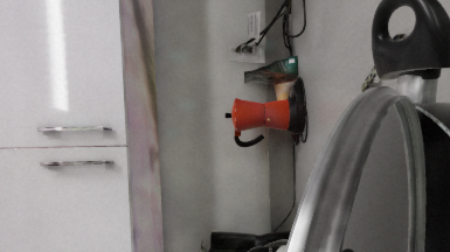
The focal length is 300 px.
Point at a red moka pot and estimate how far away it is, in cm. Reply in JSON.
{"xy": [257, 114], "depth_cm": 94.0}
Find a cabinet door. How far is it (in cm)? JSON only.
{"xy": [37, 16], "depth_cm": 72.7}
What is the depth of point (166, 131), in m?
1.099
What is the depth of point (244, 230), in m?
1.146
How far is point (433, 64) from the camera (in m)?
0.176
